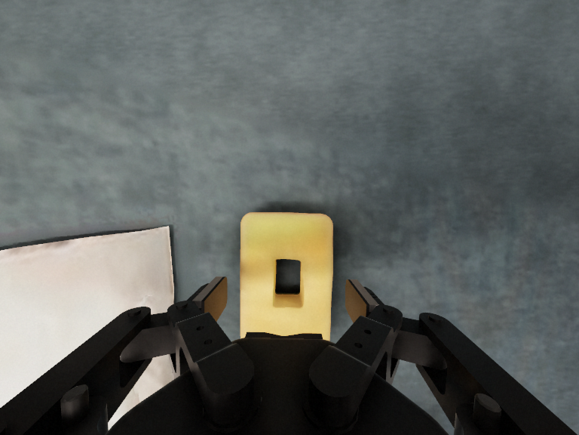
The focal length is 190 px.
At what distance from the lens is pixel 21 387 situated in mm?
132

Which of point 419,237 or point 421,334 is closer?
point 421,334

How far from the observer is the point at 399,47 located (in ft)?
0.530

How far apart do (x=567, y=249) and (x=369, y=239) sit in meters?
0.179

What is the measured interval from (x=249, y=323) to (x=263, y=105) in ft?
0.585

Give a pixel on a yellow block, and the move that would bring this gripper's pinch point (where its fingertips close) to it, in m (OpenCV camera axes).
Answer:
(283, 318), offset (-0.003, 0.027, 0.006)

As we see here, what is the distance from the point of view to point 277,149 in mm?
167

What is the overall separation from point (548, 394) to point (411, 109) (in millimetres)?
299

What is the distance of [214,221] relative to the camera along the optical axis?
0.172m

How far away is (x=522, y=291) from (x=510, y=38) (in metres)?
0.219

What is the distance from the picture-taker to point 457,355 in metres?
0.068

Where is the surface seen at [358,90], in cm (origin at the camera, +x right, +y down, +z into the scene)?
(5.8, -10.7, 16.4)

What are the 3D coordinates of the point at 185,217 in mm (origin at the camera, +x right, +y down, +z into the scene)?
(-91, 0, 172)

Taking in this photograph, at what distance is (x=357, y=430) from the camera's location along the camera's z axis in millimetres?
46

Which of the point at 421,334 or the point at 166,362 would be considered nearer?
the point at 421,334

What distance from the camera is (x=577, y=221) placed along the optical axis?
17.4 cm

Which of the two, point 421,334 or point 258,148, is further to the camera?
point 258,148

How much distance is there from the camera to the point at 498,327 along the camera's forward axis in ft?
0.593
